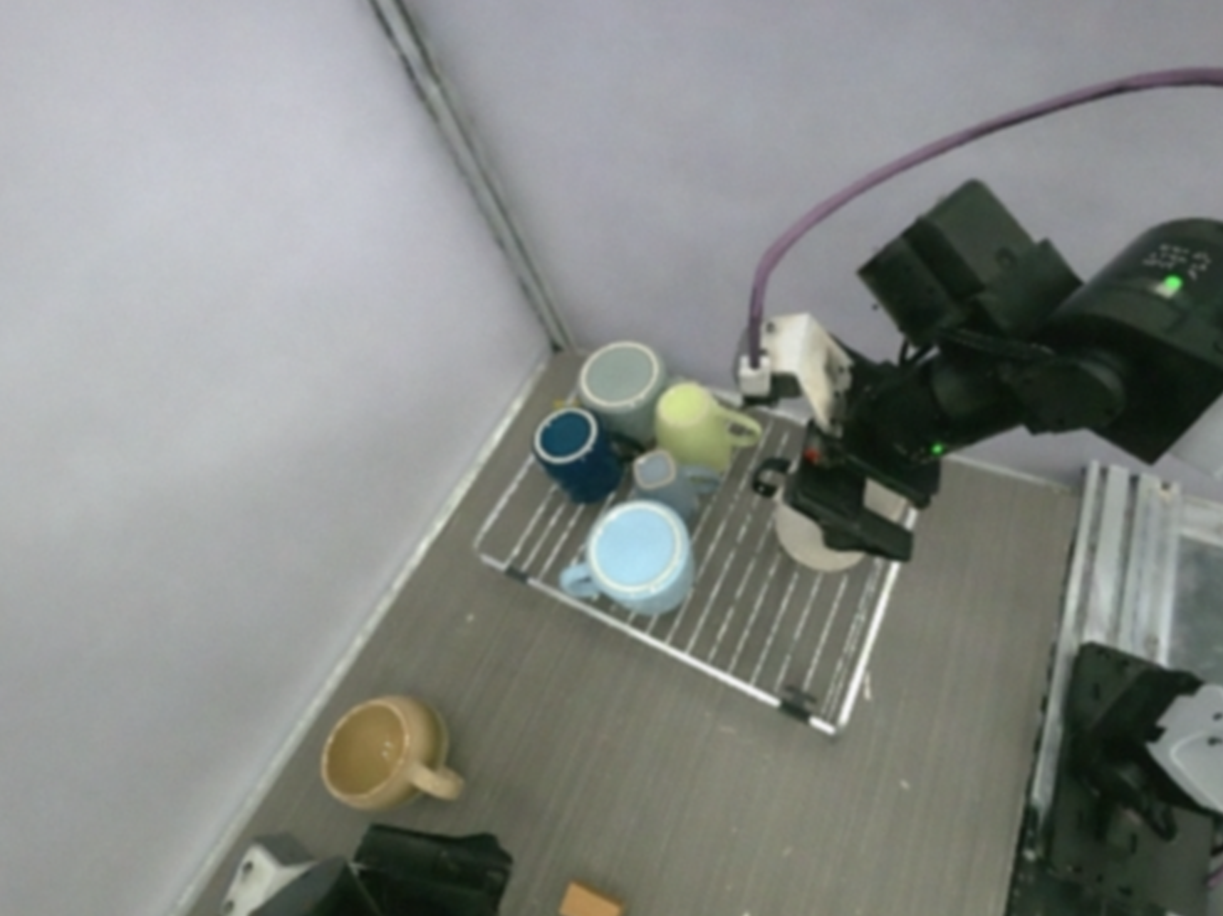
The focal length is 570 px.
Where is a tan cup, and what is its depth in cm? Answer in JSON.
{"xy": [394, 758], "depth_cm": 61.0}
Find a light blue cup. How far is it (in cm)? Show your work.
Pixel: (652, 560)
Edges: (587, 541), (695, 570)
Apparent span = sqrt((695 - 587)^2 + (570 - 541)^2) = 112 px
Physical span ≈ 11.0 cm
Distance from the camera = focal length * physical span / apparent span = 570 * 11.0 / 112 = 56.0 cm
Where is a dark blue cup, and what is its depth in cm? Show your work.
Pixel: (580, 436)
Edges: (540, 421), (618, 482)
Apparent span = sqrt((618 - 540)^2 + (482 - 421)^2) = 99 px
Physical span ≈ 11.3 cm
Distance from the camera = focal length * physical span / apparent span = 570 * 11.3 / 99 = 65.1 cm
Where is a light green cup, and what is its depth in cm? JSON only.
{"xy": [679, 422], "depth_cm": 58.8}
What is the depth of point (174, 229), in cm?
43.7
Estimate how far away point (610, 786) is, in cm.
57.2
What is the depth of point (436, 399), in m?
0.729
